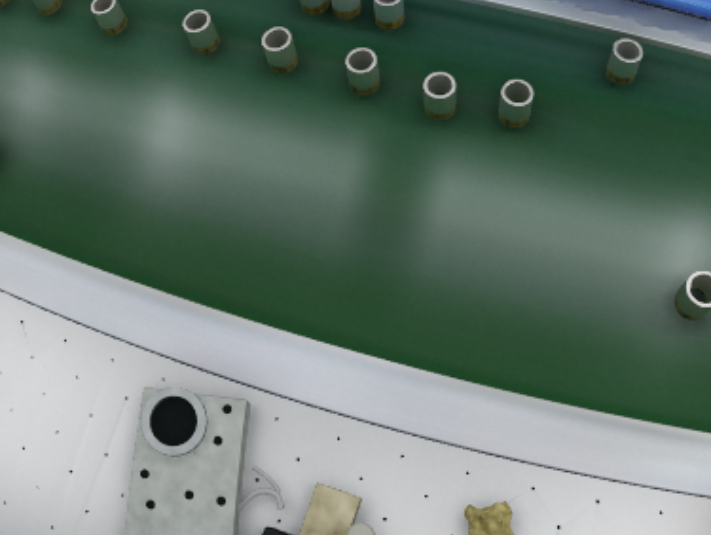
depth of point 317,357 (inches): 18.0
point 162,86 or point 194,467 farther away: point 162,86
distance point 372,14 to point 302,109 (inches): 4.1
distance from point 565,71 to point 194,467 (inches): 15.3
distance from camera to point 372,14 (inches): 22.3
